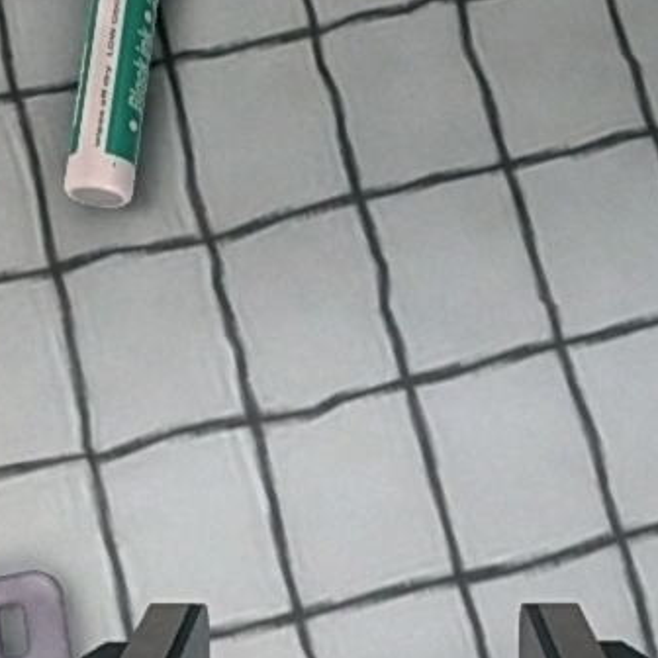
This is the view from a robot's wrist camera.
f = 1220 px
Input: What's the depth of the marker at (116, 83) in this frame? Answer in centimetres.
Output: I'd say 29.4cm.
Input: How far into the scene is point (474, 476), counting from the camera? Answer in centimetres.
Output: 28.6cm.
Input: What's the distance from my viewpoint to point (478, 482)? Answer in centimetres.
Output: The depth is 28.5cm.
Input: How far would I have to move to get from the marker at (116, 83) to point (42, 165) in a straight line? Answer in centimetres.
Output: Around 3.0cm.
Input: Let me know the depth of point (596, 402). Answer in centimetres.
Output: 29.0cm or so.
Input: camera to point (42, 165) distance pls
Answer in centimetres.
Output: Point (42, 165) sits about 30.5cm away.
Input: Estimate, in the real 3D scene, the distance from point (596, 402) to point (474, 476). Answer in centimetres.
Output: Just about 3.4cm.
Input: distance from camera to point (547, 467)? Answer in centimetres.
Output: About 28.6cm from the camera.
